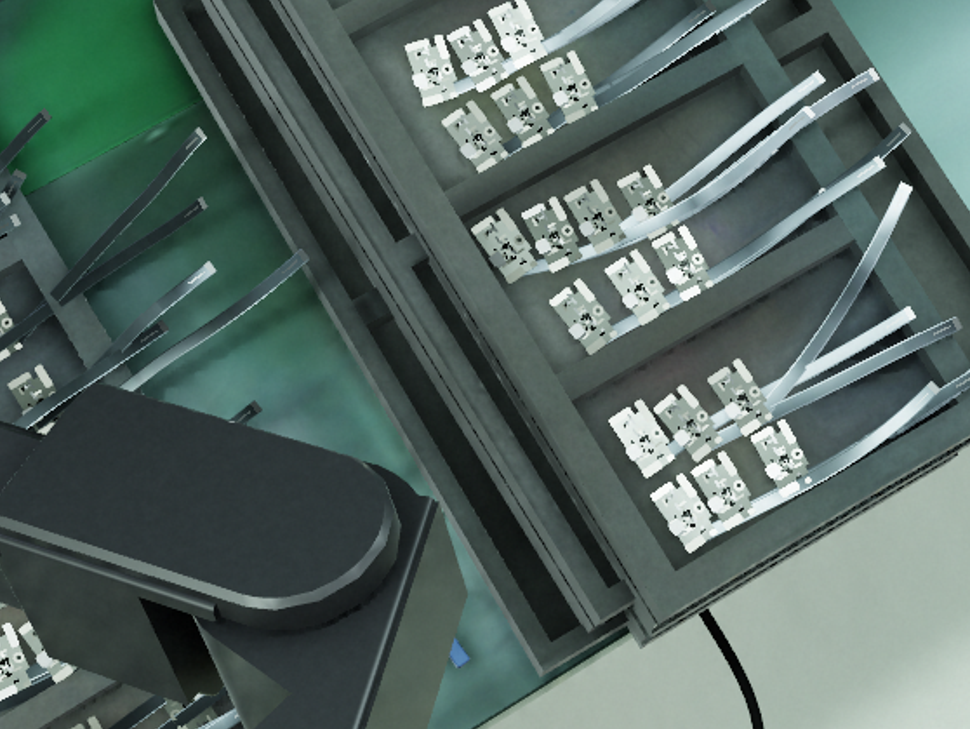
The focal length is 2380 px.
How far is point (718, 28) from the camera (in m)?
1.290
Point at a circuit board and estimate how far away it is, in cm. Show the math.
Position in the image: (510, 251)
Edges: (484, 219), (529, 274)
Span in the image = √((529 − 484)² + (274 − 219)²) = 71 px
Real span ≈ 3.8 cm
Distance from the camera = focal length × real span / span in the image = 2380 × 3.8 / 71 = 127.4 cm
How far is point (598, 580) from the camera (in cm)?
125.5
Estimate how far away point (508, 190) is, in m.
1.259
